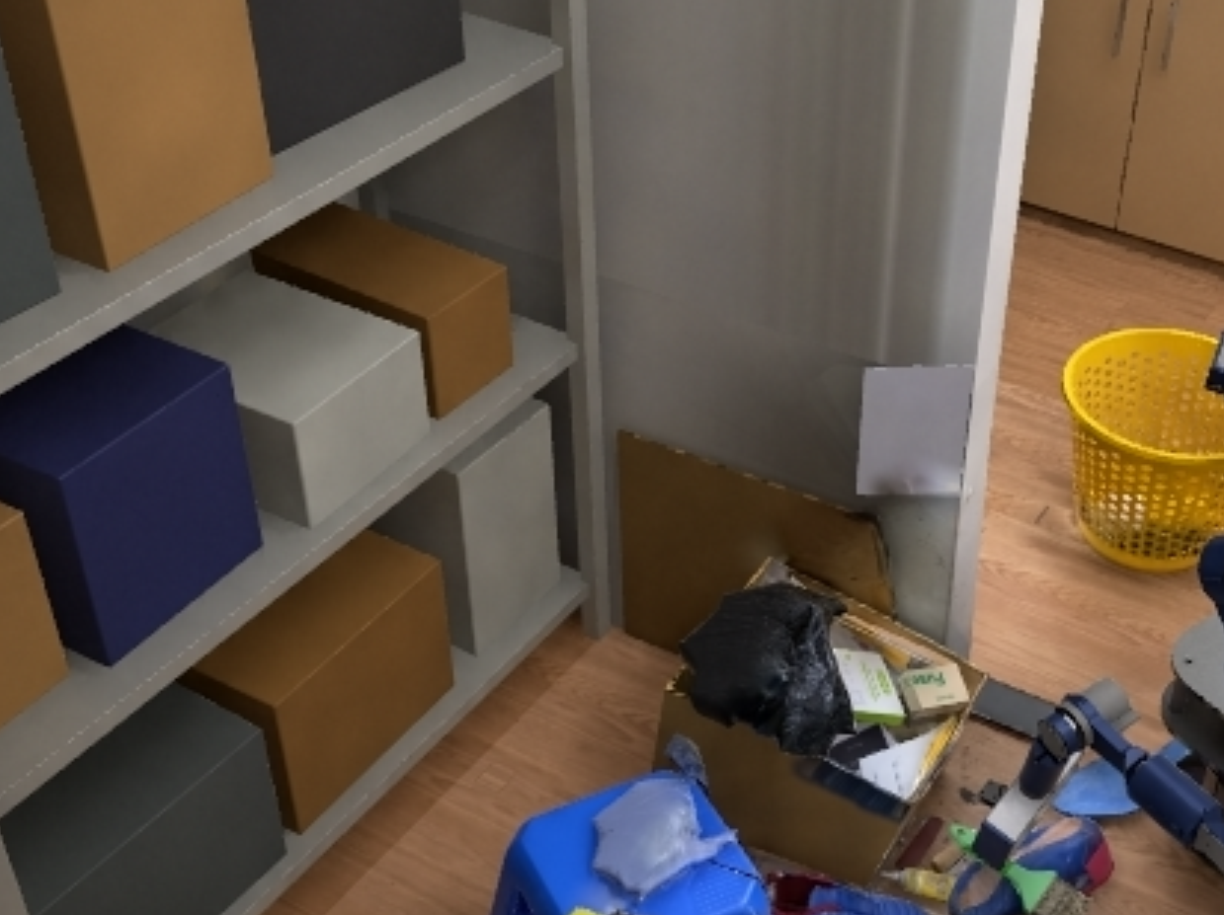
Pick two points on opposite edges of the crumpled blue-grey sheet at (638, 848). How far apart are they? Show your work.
Physical size ≈ 12.2 cm
Edge pixels: (603, 876), (693, 806)
Size in the image = √((693 − 603)² + (876 − 806)²) = 114 px
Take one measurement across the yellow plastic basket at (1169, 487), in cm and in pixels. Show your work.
Physical size ≈ 39.2 cm
Edge pixels: (1093, 544), (1209, 337)
Size in the image = √((1209 − 1093)² + (544 − 337)²) = 237 px
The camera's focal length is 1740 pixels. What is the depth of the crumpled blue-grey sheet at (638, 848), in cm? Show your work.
Depth = focal length × physical size / size in the image = 1740 × 12.2 / 114 = 186.2 cm
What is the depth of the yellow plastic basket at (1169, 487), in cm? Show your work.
Depth = focal length × physical size / size in the image = 1740 × 39.2 / 237 = 287.8 cm
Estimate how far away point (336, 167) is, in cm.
177.6
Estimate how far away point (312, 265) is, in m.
2.122
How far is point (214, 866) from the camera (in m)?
1.983
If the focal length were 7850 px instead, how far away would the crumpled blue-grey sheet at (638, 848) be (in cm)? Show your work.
Depth = focal length × physical size / size in the image = 7850 × 12.2 / 114 = 840.1 cm
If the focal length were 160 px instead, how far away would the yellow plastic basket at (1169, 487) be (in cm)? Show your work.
Depth = focal length × physical size / size in the image = 160 × 39.2 / 237 = 26.5 cm
